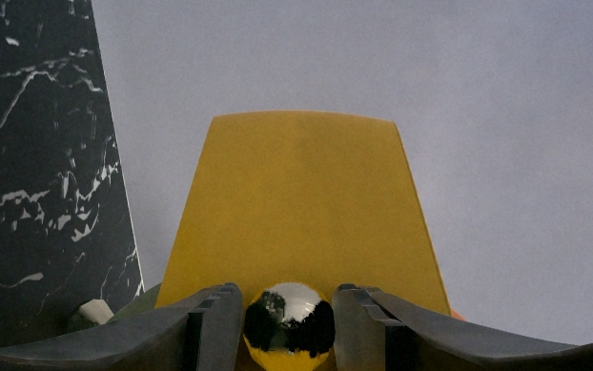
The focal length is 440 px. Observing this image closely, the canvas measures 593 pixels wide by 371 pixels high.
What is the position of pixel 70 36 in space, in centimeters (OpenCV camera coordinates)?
(-13.3, -8.7, 25.6)

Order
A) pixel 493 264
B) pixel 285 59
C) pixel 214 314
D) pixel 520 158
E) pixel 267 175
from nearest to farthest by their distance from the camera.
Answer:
pixel 214 314
pixel 267 175
pixel 285 59
pixel 520 158
pixel 493 264

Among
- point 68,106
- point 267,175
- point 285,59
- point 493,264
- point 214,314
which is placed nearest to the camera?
point 214,314

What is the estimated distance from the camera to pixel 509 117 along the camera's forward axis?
1.155ft

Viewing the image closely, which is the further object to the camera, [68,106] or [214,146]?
[68,106]

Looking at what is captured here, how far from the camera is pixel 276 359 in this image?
10.0cm

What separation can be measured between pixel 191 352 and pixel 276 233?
7.7 centimetres

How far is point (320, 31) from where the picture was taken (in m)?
0.322

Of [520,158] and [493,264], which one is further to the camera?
[493,264]

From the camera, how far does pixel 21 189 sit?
0.702 ft

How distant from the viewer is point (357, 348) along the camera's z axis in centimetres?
8.2

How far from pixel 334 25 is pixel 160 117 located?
153 millimetres

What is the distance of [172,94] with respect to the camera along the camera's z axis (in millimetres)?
342

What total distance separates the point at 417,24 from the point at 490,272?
248mm

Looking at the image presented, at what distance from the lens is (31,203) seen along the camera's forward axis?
22.3 cm

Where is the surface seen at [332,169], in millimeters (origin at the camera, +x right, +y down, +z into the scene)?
(14, -6, 168)

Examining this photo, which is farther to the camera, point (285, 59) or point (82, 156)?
point (285, 59)

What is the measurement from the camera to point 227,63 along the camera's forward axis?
333 millimetres

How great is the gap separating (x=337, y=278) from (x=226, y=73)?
0.806 ft

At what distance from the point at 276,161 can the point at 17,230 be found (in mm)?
137

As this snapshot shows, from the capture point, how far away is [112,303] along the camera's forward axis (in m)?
0.320

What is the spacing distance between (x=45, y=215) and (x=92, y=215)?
0.053 metres

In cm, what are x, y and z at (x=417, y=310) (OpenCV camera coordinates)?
(2.0, 2.0, 7.1)
